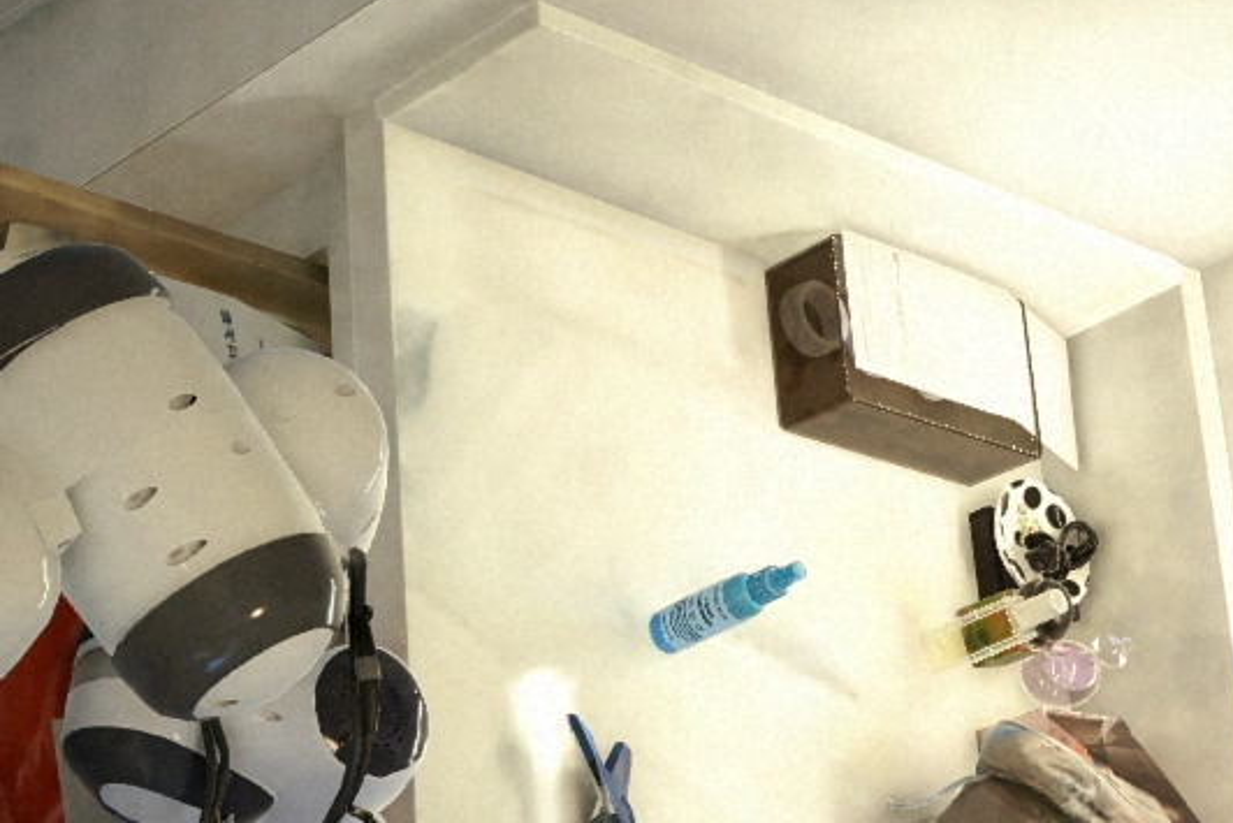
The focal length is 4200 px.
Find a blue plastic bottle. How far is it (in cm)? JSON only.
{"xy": [689, 629], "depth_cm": 269.9}
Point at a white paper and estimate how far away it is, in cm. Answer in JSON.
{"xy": [907, 311], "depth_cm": 293.1}
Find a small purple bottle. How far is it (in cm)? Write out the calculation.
Position in the image: (1071, 664)
Opposite edges: (1027, 693), (1130, 641)
Size in the image = sqrt((1130 - 1027)**2 + (693 - 641)**2) = 115 px
Actual size ~ 8.4 cm
Distance from the camera = focal length * actual size / size in the image = 4200 * 8.4 / 115 = 306.8 cm
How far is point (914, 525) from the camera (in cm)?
297.0
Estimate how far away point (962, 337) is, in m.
2.966
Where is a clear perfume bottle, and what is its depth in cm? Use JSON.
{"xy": [979, 631], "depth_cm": 289.0}
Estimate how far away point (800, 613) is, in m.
2.842
